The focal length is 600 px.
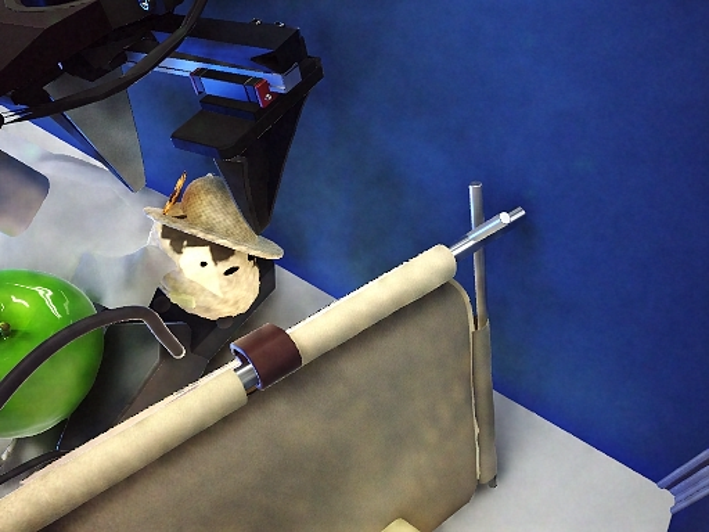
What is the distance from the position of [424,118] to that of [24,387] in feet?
0.679

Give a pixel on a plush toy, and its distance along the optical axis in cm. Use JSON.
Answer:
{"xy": [212, 251], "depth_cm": 29.1}

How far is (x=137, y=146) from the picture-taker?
12.17 inches

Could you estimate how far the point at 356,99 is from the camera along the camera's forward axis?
26.3cm

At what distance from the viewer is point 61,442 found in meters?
0.302

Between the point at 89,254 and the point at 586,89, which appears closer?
the point at 586,89

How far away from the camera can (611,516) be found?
0.314 metres

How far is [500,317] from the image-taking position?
1.009ft

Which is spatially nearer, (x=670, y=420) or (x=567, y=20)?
(x=567, y=20)

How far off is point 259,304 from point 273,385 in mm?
177

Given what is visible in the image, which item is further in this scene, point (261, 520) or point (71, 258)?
point (71, 258)

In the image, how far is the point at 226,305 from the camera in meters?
0.308

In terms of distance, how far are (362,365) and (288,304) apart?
0.169 meters

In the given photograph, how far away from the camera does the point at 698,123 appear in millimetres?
190

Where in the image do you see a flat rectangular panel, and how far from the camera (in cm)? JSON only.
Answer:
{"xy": [198, 459], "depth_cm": 18.6}

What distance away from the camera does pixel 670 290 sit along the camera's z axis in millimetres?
238

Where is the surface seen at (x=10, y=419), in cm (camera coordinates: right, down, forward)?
(-15.2, 6.8, 26.5)

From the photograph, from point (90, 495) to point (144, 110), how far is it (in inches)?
10.23

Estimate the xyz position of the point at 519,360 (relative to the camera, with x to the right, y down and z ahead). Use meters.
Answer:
(0.089, 0.051, 0.322)
